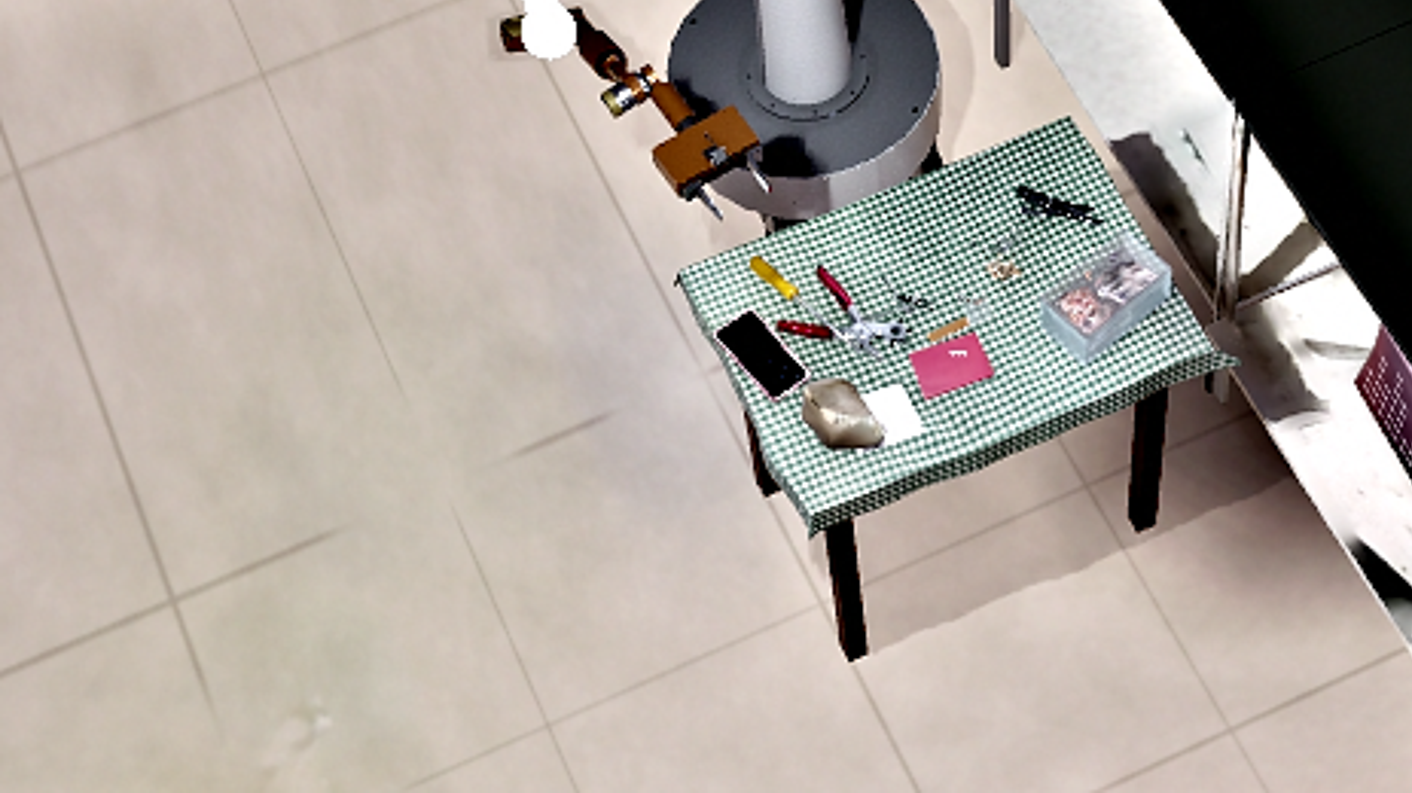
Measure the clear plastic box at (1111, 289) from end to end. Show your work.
Actual span ≈ 21.9 cm
Endpoints: (1053, 338), (1155, 254)
Span in pixels = √((1155 - 1053)² + (338 - 254)²) = 132 px
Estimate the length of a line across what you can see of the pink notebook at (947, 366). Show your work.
Actual span ≈ 12.3 cm
Endpoints: (915, 378), (984, 354)
Span in pixels = √((984 - 915)² + (378 - 354)²) = 73 px
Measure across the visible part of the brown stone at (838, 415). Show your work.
Actual span ≈ 13.7 cm
Endpoints: (812, 381), (863, 448)
Span in pixels = √((863 - 812)² + (448 - 381)²) = 84 px
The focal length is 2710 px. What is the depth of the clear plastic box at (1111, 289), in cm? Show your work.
Depth = focal length × actual span / span in pixels = 2710 × 21.9 / 132 = 449.6 cm
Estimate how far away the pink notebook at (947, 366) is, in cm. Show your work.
Depth = focal length × actual span / span in pixels = 2710 × 12.3 / 73 = 456.6 cm
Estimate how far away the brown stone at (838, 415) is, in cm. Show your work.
Depth = focal length × actual span / span in pixels = 2710 × 13.7 / 84 = 442.0 cm
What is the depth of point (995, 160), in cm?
473.0
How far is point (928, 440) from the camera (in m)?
4.446
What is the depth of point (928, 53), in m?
5.338
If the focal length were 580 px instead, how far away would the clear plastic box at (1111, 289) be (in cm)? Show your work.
Depth = focal length × actual span / span in pixels = 580 × 21.9 / 132 = 96.2 cm
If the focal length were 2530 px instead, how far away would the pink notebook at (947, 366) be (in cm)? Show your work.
Depth = focal length × actual span / span in pixels = 2530 × 12.3 / 73 = 426.3 cm
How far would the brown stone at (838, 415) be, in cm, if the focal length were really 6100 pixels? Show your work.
Depth = focal length × actual span / span in pixels = 6100 × 13.7 / 84 = 994.9 cm
